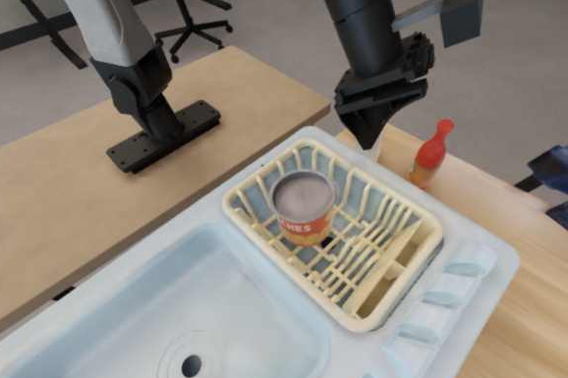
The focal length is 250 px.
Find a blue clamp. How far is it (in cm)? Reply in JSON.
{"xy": [554, 168], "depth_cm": 31.1}
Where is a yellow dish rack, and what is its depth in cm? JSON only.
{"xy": [369, 297], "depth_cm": 23.6}
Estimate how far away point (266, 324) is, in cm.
24.7
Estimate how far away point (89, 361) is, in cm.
23.5
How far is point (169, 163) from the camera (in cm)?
45.1
